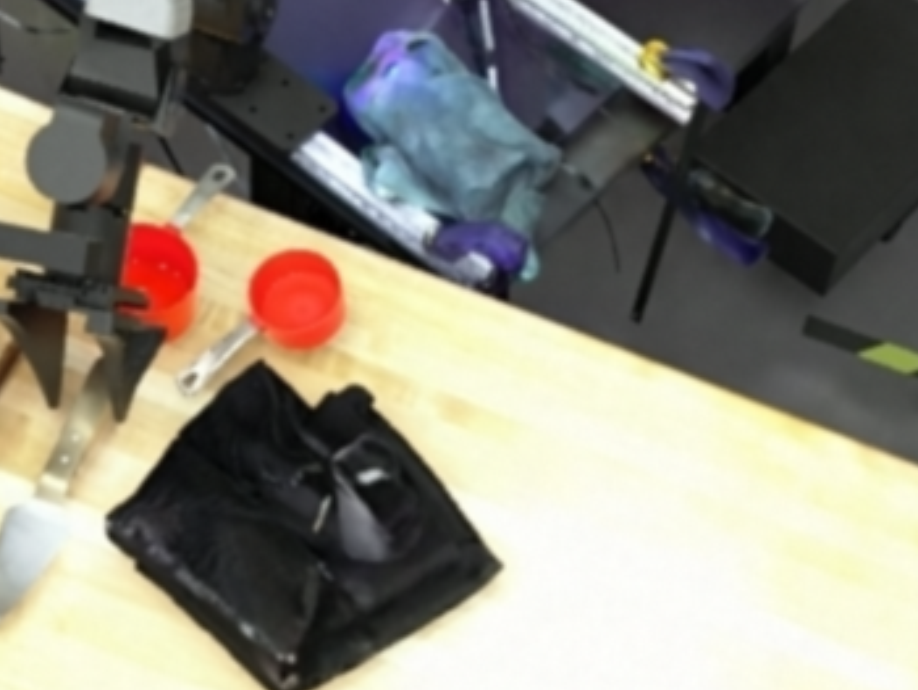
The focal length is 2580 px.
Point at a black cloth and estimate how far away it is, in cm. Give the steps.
Pixel: (347, 544)
Edges: (196, 414), (387, 647)
Size in pixels = √((387 − 196)² + (647 − 414)²) = 301 px
Physical size ≈ 22.6 cm
Distance from the camera = focal length × physical size / size in pixels = 2580 × 22.6 / 301 = 193.7 cm
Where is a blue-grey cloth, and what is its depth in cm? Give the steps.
Pixel: (499, 174)
Edges: (356, 73), (534, 227)
Size in pixels = √((534 − 356)² + (227 − 73)²) = 235 px
Physical size ≈ 20.2 cm
Distance from the camera = focal length × physical size / size in pixels = 2580 × 20.2 / 235 = 221.8 cm
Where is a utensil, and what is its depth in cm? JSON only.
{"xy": [19, 547], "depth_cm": 188.6}
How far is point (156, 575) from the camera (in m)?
1.882
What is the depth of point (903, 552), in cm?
200.2
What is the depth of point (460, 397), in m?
2.011
